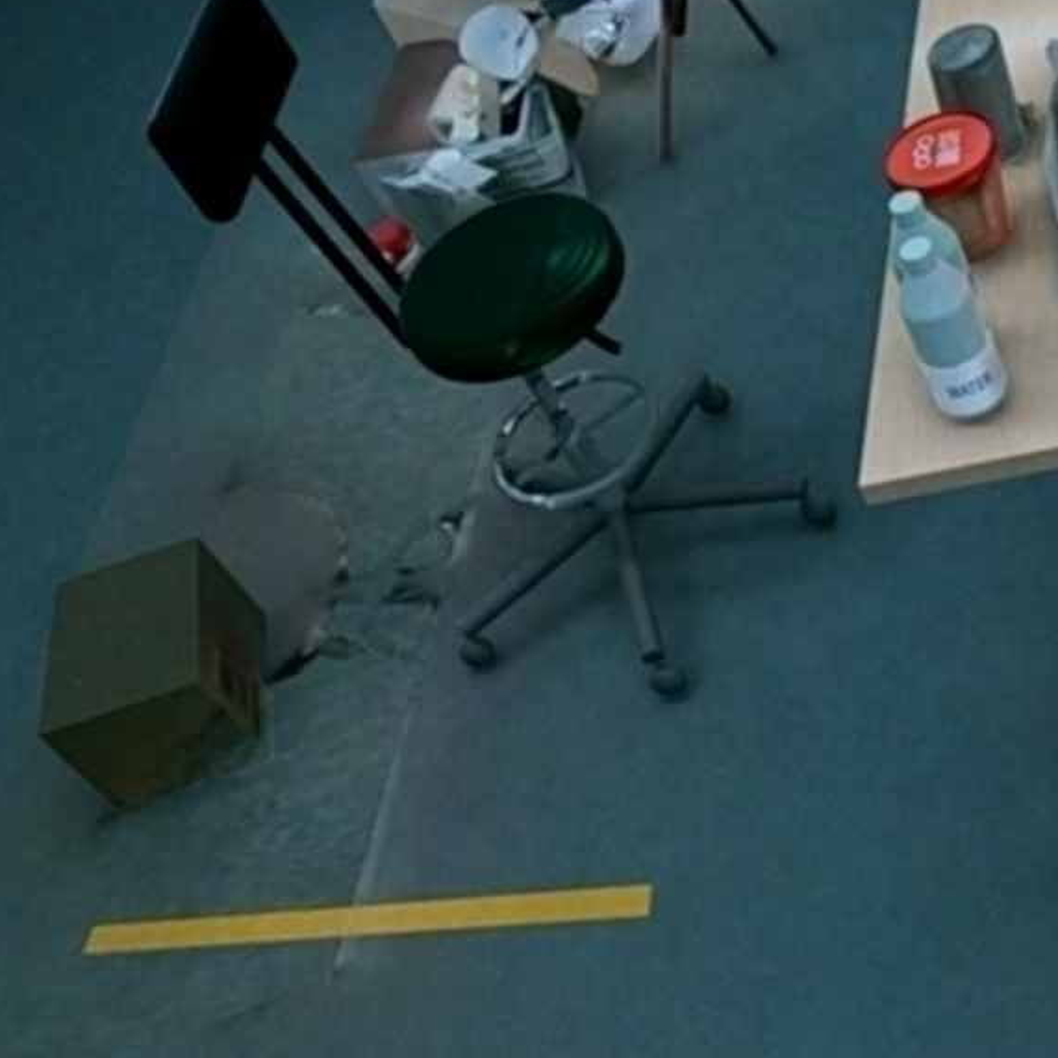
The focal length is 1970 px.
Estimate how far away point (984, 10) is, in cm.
199.7
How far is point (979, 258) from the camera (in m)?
1.757
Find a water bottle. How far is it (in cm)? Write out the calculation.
Pixel: (936, 297)
Edges: (917, 354), (986, 326)
Size in pixels = √((986 - 917)² + (354 - 326)²) = 74 px
Real size ≈ 6.0 cm
Distance = focal length · real size / size in pixels = 1970 · 6.0 / 74 = 159.7 cm
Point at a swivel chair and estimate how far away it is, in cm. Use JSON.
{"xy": [553, 256], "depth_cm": 234.5}
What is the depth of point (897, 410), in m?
1.679
